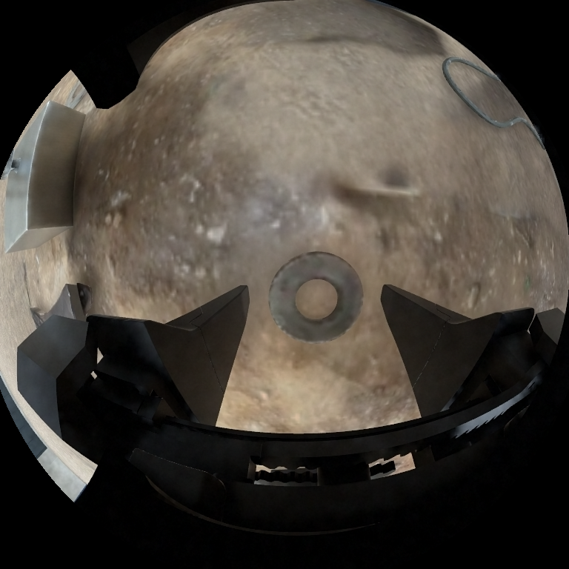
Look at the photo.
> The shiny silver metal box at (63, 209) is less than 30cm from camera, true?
yes
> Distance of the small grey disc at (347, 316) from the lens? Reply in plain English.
The small grey disc at (347, 316) appears at a camera distance of 12.0cm.
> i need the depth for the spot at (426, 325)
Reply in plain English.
The z-distance from the camera to the spot at (426, 325) is 6.8cm.
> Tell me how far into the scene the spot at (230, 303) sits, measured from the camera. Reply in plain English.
From the lens, the spot at (230, 303) is about 8.5cm away.
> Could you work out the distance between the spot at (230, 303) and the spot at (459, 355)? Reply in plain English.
In the real scene, the spot at (230, 303) and the spot at (459, 355) are separated by 8.9cm, point to point.
